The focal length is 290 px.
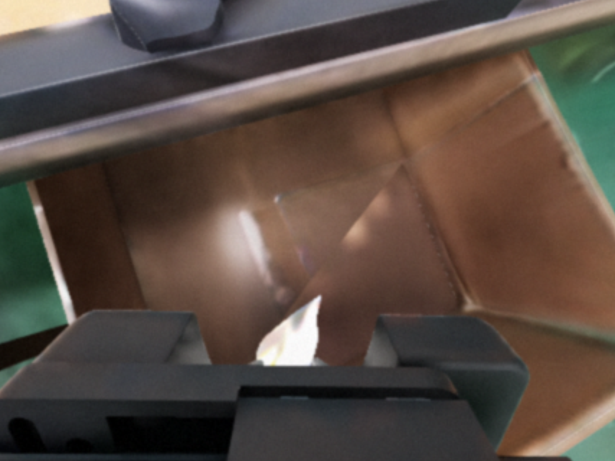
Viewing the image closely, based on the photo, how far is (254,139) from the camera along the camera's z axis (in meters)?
0.354

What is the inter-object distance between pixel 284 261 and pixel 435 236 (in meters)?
0.193

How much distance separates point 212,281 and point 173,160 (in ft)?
0.499

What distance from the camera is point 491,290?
31.4 centimetres

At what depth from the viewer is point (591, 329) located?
0.746 ft

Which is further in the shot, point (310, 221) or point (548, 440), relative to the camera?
point (310, 221)

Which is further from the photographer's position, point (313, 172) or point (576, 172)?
point (313, 172)

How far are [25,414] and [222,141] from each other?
348 millimetres

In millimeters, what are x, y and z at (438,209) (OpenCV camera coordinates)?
(157, -28, 353)

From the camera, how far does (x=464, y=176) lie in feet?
0.967

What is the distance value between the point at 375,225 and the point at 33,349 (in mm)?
469

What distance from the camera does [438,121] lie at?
0.995 feet

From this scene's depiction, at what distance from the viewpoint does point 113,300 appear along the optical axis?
222 mm

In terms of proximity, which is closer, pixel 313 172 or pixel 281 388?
pixel 281 388

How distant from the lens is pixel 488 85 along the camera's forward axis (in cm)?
23.5

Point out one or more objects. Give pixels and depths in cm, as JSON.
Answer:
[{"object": "crumpled white scrap", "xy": [295, 340], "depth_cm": 14.2}]

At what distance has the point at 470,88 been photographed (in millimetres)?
253

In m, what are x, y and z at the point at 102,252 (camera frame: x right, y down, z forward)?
(-0.169, 0.017, 0.235)
